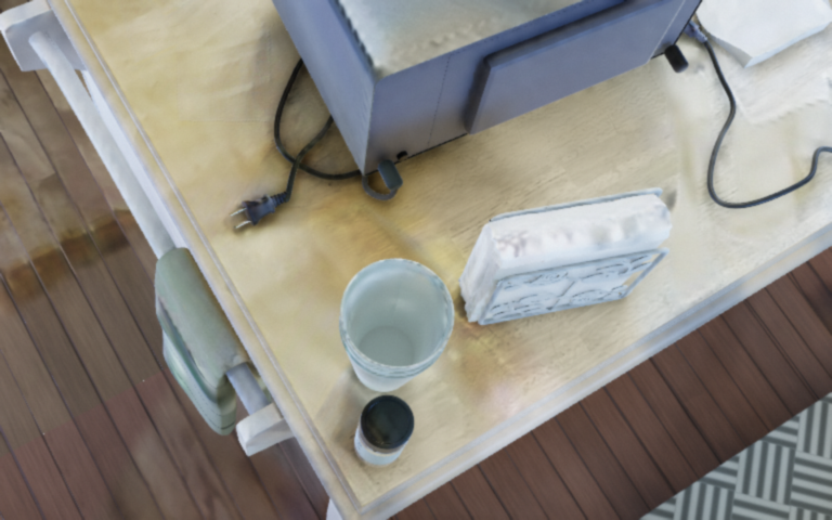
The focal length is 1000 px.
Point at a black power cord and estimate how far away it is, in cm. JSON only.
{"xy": [262, 209], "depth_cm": 95.2}
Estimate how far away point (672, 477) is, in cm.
184.0
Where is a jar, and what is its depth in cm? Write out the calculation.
Pixel: (382, 438)
Opposite edges: (359, 419), (406, 443)
Size in the image = sqrt((406 - 359)^2 + (443 - 419)^2) = 53 px
True size: about 4.3 cm
Distance = focal length * true size / size in the image = 1000 * 4.3 / 53 = 81.1 cm
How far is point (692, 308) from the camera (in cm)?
98.0
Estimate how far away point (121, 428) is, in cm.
177.8
